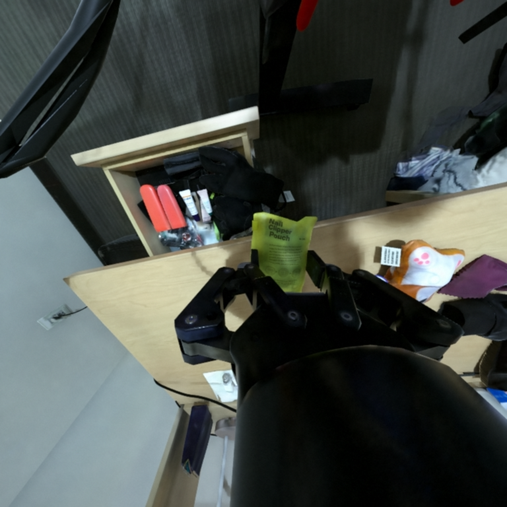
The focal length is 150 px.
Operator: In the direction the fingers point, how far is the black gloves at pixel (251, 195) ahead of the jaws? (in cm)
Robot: Around 18.7 centimeters forward.
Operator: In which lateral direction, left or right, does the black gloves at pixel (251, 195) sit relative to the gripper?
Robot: From what I can see, left.
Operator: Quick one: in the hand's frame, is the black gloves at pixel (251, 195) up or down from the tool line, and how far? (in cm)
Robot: Offset is 5.1 centimeters up.
